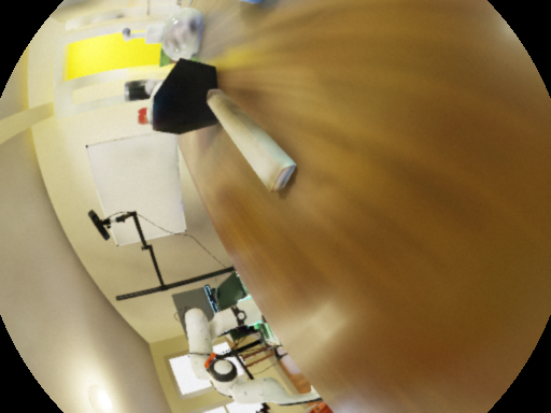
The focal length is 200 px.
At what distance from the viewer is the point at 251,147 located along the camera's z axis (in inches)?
3.15

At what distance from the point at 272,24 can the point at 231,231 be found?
5.73 inches

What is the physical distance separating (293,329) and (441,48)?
0.442 feet

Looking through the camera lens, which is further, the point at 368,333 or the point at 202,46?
the point at 202,46

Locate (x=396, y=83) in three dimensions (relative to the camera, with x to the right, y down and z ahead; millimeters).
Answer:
(28, -29, 36)

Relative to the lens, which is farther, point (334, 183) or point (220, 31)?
point (220, 31)

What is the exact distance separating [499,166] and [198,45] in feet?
0.88

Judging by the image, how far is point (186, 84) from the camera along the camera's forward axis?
12.1cm

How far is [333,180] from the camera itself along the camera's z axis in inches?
2.42

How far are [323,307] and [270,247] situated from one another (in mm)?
43

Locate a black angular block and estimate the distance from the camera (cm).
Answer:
[191,108], 12.4 cm

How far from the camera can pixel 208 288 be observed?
1.25 meters

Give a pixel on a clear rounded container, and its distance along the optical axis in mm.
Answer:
[181, 22], 139 mm

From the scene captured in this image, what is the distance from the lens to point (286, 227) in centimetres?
9.0

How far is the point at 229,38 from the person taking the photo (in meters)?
0.11

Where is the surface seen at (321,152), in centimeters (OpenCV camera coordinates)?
(1.5, -1.8, 6.3)

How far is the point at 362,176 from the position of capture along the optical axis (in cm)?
5.2

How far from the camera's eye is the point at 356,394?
6.2 cm

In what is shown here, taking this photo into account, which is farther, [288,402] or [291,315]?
[288,402]
